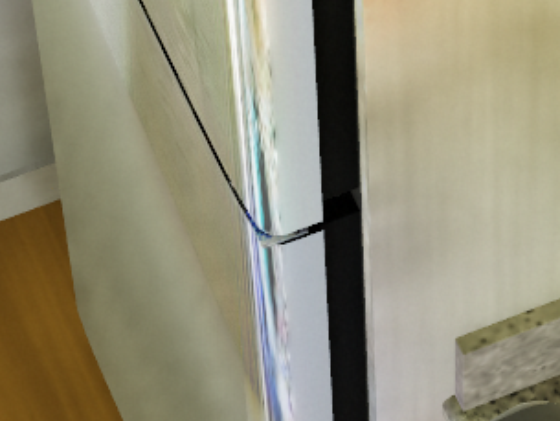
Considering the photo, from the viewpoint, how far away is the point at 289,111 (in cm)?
346.7

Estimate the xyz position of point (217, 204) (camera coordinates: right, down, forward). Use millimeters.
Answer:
(-54, -5, 3753)

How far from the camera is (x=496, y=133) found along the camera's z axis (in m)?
3.570

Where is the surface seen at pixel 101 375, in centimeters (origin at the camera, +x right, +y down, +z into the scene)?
(-20.4, 19.0, 498.4)

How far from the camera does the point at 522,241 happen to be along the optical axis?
3.735m

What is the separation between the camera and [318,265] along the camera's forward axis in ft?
12.087

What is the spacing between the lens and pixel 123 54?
3.950m

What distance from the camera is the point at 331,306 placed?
377.4cm

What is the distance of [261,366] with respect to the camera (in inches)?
151.64

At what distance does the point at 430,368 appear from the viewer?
151.78 inches

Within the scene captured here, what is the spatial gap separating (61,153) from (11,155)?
425 mm

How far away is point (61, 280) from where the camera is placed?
5.053 m

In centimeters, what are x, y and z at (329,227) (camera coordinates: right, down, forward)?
(4.2, 1.4, 366.4)
